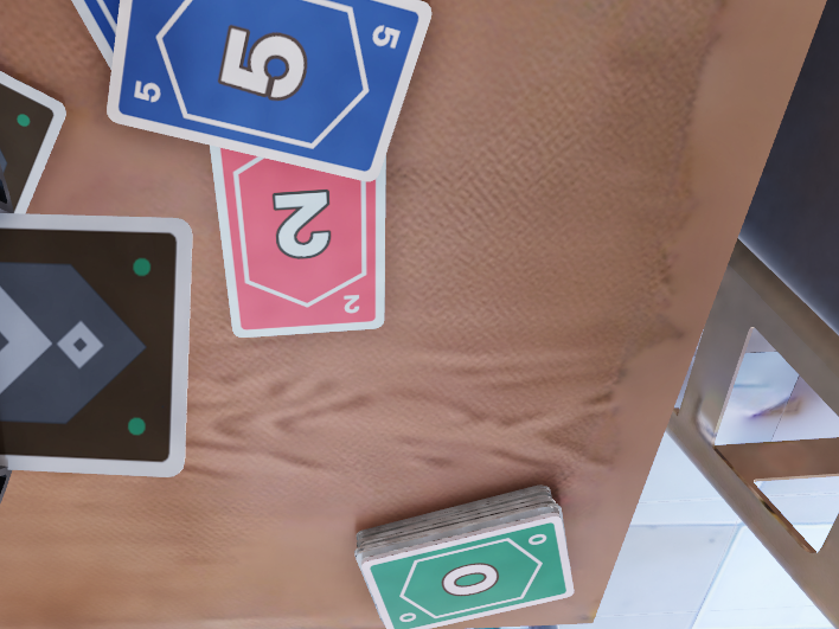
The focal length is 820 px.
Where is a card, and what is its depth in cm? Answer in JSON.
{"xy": [87, 382], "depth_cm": 17.0}
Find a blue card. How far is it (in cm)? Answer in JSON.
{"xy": [241, 43], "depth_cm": 22.8}
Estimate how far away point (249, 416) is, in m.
0.314
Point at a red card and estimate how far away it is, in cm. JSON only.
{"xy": [330, 274], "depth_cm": 27.5}
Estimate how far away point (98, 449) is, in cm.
17.0
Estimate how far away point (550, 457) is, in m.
0.333
